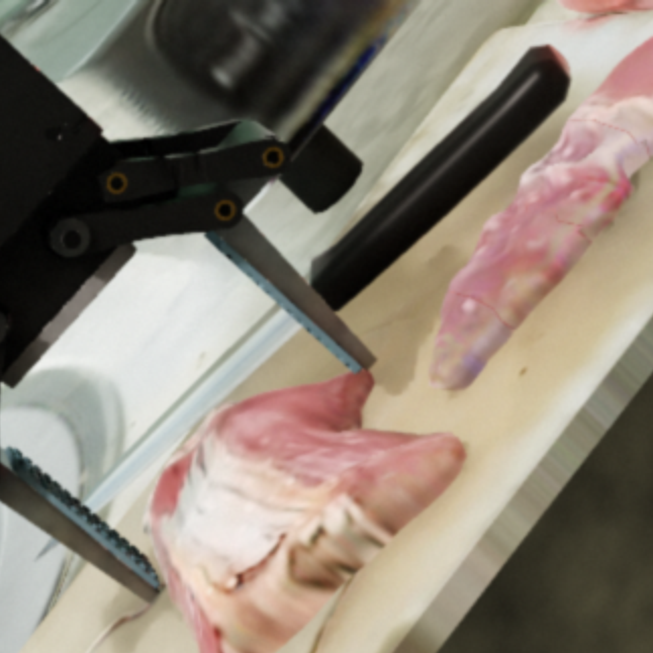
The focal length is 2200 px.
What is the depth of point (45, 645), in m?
0.749
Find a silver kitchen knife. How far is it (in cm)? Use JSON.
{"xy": [476, 160], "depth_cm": 70.1}
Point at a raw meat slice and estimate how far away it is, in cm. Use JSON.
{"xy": [478, 332], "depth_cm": 63.3}
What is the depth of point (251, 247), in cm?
63.8
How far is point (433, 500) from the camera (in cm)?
60.6
